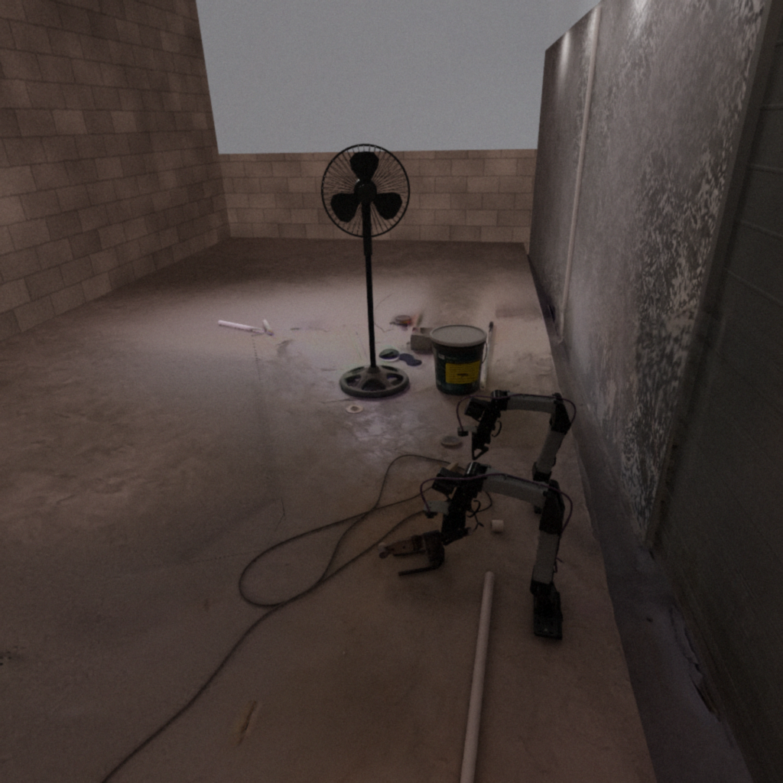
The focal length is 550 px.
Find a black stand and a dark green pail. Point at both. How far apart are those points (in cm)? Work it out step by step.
Black stand: pixel (388, 375), depth: about 334.7 cm
Dark green pail: pixel (463, 370), depth: about 312.9 cm
Offset in the image plane: about 42.5 cm
Depth offset = 334.7 - 312.9 = 21.8 cm
Total distance = sqrt(offset in the image plane^2 + depth offset^2) = sqrt(42.5^2 + 21.8^2) = 47.8 cm
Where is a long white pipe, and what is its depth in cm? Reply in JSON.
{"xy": [479, 674], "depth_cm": 156.5}
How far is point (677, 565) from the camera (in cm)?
200.9
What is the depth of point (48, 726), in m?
1.493
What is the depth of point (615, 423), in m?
2.765
